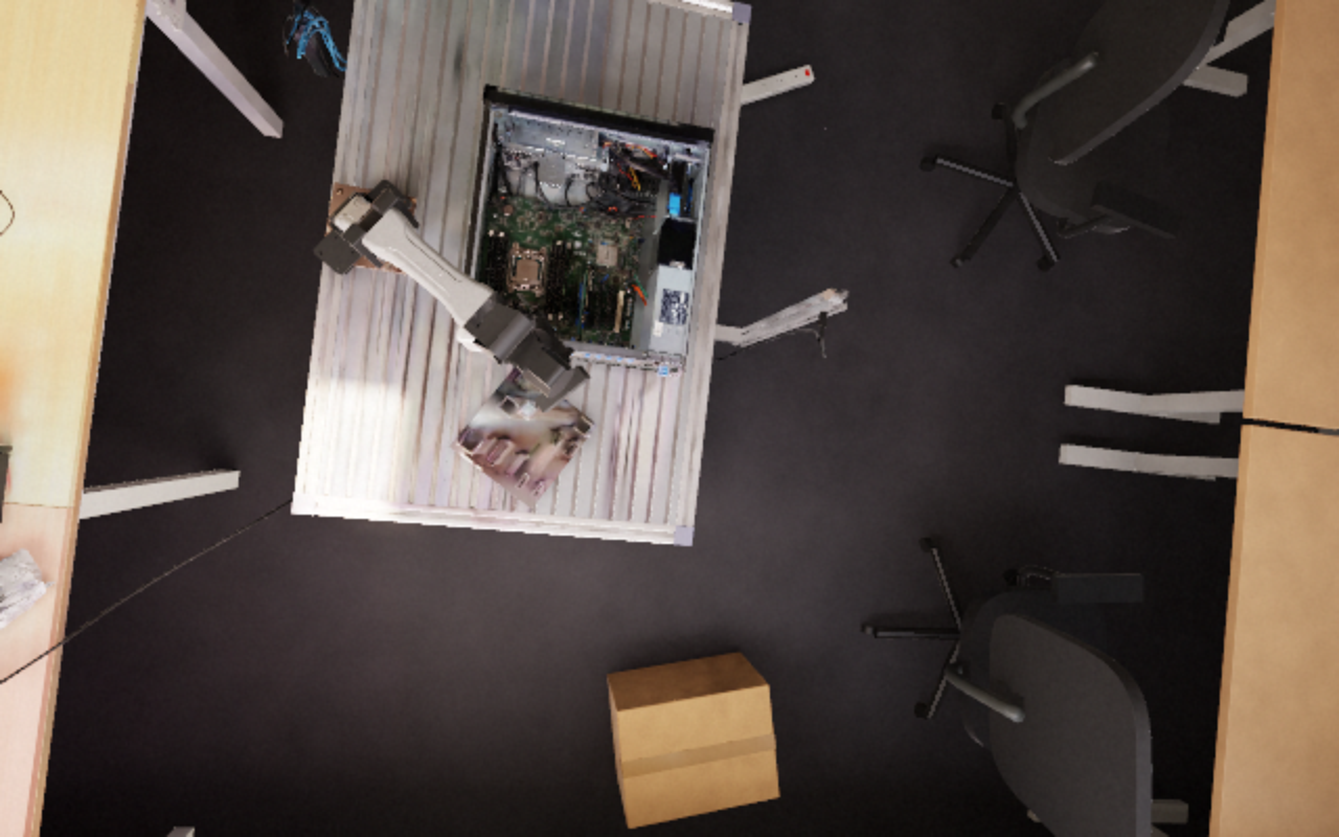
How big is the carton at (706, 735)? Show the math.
Real size ≈ 46.8 cm
Edge pixels: (615, 751), (771, 725)
Size in pixels = √((771 - 615)² + (751 - 725)²) = 158 px
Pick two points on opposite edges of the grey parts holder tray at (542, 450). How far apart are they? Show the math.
Real size ≈ 21.0 cm
Edge pixels: (483, 404), (564, 467)
Size in pixels = √((564 - 483)² + (467 - 404)²) = 103 px
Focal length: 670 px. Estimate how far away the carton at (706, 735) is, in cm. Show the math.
Depth = focal length · real size / size in pixels = 670 · 46.8 / 158 = 198.5 cm
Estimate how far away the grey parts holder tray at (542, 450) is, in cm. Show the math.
Depth = focal length · real size / size in pixels = 670 · 21.0 / 103 = 136.6 cm
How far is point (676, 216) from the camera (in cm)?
126.0
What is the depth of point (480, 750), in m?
2.122
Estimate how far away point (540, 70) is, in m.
1.380
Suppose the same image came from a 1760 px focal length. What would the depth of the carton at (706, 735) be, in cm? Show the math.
Depth = focal length · real size / size in pixels = 1760 · 46.8 / 158 = 521.3 cm
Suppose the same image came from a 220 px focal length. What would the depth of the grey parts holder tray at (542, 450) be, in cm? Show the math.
Depth = focal length · real size / size in pixels = 220 · 21.0 / 103 = 44.9 cm
